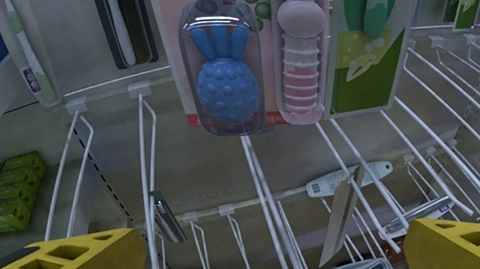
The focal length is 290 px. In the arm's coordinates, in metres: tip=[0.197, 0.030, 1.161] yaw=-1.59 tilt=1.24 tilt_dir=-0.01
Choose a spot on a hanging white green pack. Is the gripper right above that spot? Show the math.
Hanging white green pack: pixel (28, 53)
Going straight down, the gripper lands: below the picture
Gap right in the picture ≈ -0.243 m
Gap up in the picture ≈ 0.178 m
Picture right, in the arm's axes = (cos(yaw), sin(yaw)) = (cos(-1.59), sin(-1.59)) = (-0.019, -1.000)
Picture up, in the arm's axes = (-sin(yaw), cos(yaw)) = (1.000, -0.019)
Move = gap right * picture right + gap up * picture up = -0.243 * (-0.019, -1.000) + 0.178 * (1.000, -0.019) = (0.183, 0.240) m
Target = tip + move = (0.197, 0.030) + (0.183, 0.240) = (0.380, 0.270) m
Distance to move = sqrt(0.183^2 + 0.240^2) = 0.302 m
Lined up (within 0.02 m)? 0.302 >= 0.02, so no
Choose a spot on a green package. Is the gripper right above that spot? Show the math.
Green package: pixel (377, 50)
Going straight down, the gripper lands: below the picture
Gap right in the picture ≈ 0.076 m
Gap up in the picture ≈ 0.130 m
Picture right, in the arm's axes = (cos(yaw), sin(yaw)) = (cos(-1.59), sin(-1.59)) = (-0.019, -1.000)
Picture up, in the arm's axes = (-sin(yaw), cos(yaw)) = (1.000, -0.019)
Move = gap right * picture right + gap up * picture up = 0.076 * (-0.019, -1.000) + 0.130 * (1.000, -0.019) = (0.129, -0.078) m
Target = tip + move = (0.197, 0.030) + (0.129, -0.078) = (0.326, -0.048) m
Distance to move = sqrt(0.129^2 + (-0.078)^2) = 0.151 m
Lined up (within 0.02 m)? 0.151 >= 0.02, so no
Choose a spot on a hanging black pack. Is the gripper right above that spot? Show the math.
Hanging black pack: pixel (123, 33)
Going straight down, the gripper lands: below the picture
Gap right in the picture ≈ -0.161 m
Gap up in the picture ≈ 0.248 m
Picture right, in the arm's axes = (cos(yaw), sin(yaw)) = (cos(-1.59), sin(-1.59)) = (-0.019, -1.000)
Picture up, in the arm's axes = (-sin(yaw), cos(yaw)) = (1.000, -0.019)
Move = gap right * picture right + gap up * picture up = -0.161 * (-0.019, -1.000) + 0.248 * (1.000, -0.019) = (0.251, 0.156) m
Target = tip + move = (0.197, 0.030) + (0.251, 0.156) = (0.448, 0.186) m
Distance to move = sqrt(0.251^2 + 0.156^2) = 0.296 m
Lined up (within 0.02 m)? 0.296 >= 0.02, so no
